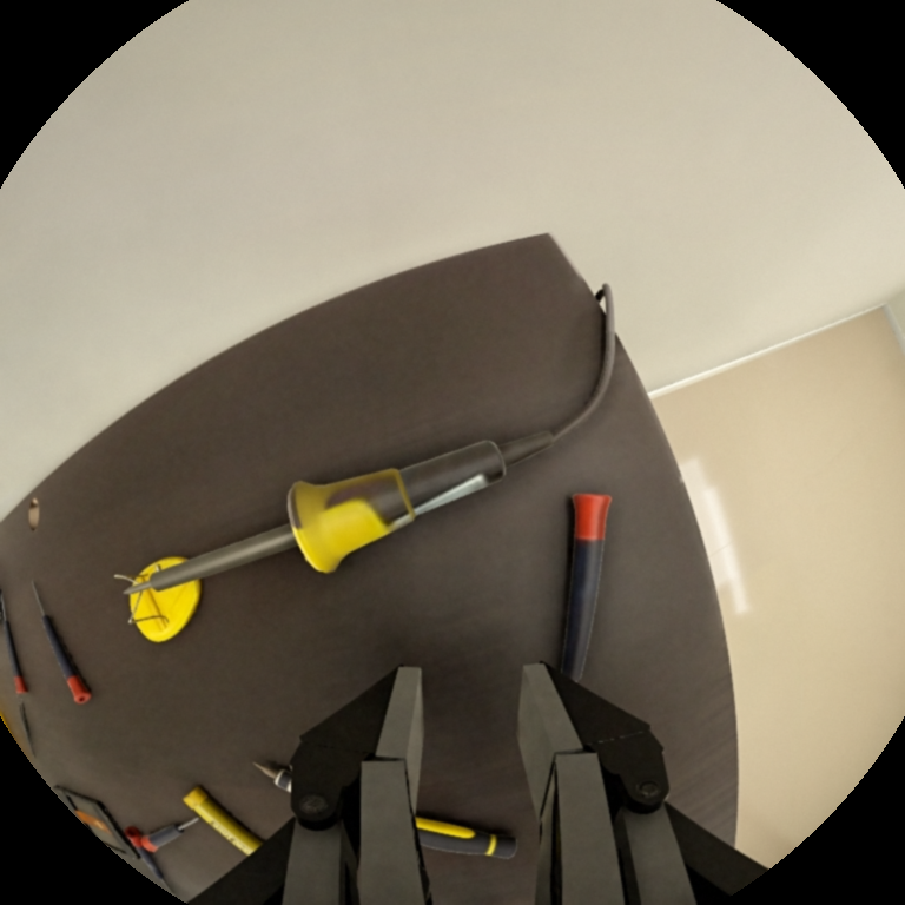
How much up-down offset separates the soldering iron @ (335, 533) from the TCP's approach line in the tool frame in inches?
up 1.8 inches
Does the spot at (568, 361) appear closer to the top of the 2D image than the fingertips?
yes
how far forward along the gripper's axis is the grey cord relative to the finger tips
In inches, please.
2.4 inches
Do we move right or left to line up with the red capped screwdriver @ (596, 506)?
right
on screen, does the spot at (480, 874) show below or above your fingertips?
below
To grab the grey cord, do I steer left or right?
right
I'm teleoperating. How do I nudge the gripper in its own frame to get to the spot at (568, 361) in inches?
right 2.0 inches, then up 4.7 inches, then forward 2.8 inches
